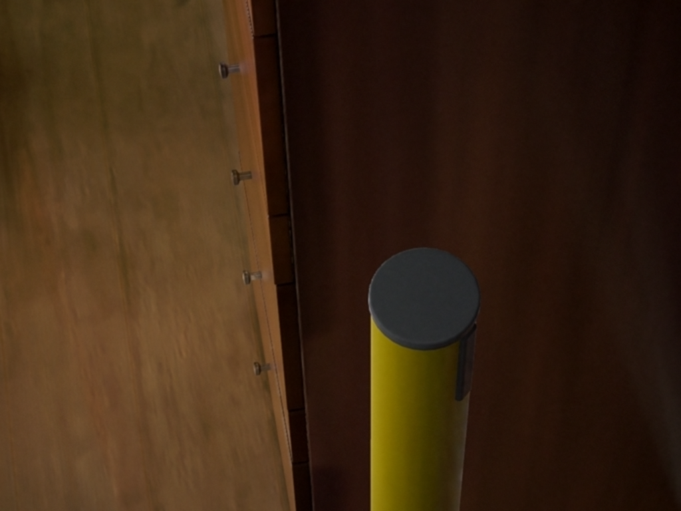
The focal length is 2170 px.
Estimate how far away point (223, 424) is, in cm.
236.7
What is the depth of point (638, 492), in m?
2.194
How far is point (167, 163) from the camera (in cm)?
253.6
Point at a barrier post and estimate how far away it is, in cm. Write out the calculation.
Location: (429, 402)
Edge pixels: (371, 379), (472, 379)
Span in the image = 472 - 371 = 101 px
True span ≈ 6.6 cm
Depth = focal length * true span / span in the image = 2170 * 6.6 / 101 = 141.8 cm
